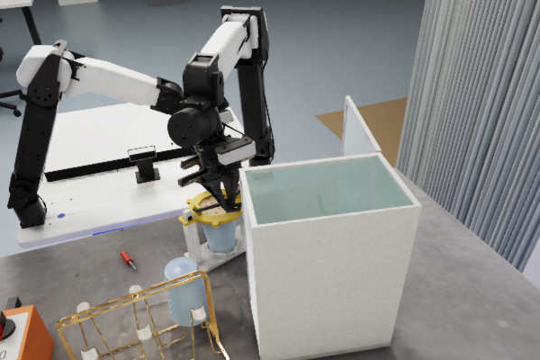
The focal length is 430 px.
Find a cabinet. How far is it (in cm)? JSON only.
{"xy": [333, 294], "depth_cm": 64.7}
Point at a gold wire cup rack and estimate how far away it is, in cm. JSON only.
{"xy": [147, 336], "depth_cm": 62.0}
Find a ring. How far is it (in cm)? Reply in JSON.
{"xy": [197, 211], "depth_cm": 85.2}
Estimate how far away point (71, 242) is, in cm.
101.3
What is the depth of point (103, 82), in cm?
88.3
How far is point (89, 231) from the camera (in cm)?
105.9
